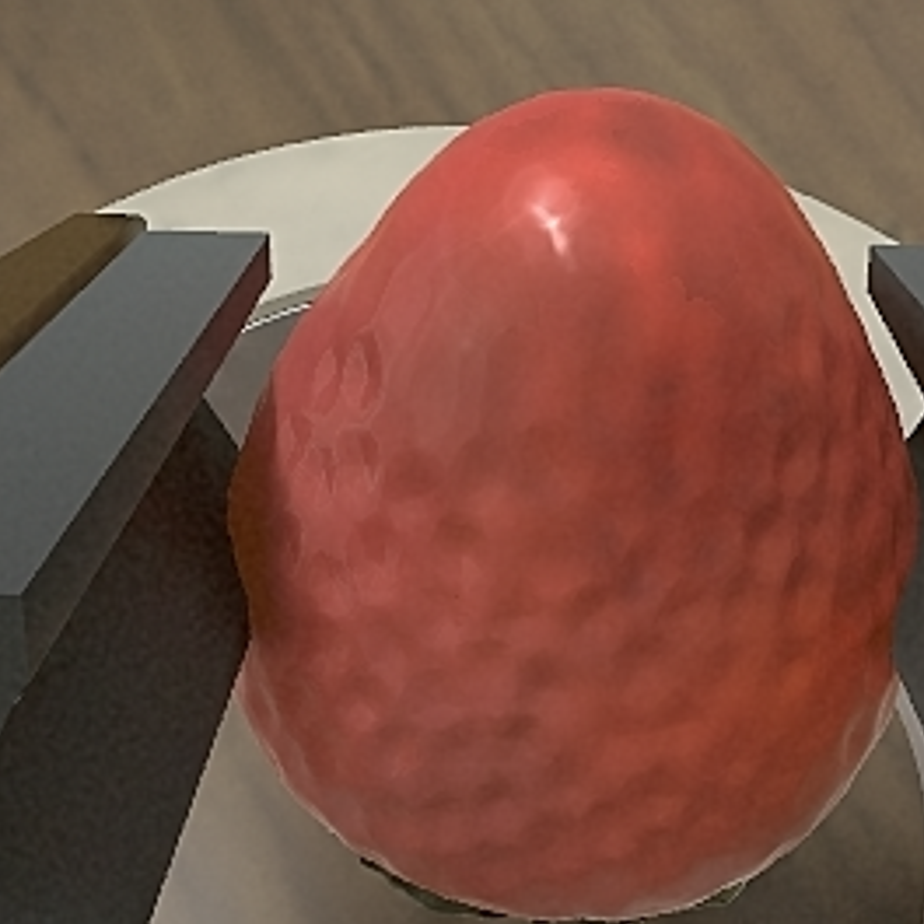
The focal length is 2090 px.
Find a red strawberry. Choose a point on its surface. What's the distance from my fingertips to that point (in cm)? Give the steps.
Where the fingertips would meet: pixel (568, 399), depth ~ 13.1 cm
Red strawberry: pixel (540, 558), depth ~ 10.3 cm
Ahead = object depth - fingertip depth = 10.3 - 13.1 = -2.8 cm
Right of the fingertips ~ -0.1 cm
Down from the fingertips ~ 1.3 cm
Total distance = sqrt(ahead**2 + right**2 + down**2) = sqrt((-2.8)**2 + (-0.1)**2 + 1.3**2) = 3.1 cm
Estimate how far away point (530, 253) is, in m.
0.094
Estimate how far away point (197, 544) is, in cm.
11.4
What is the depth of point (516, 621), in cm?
10.6
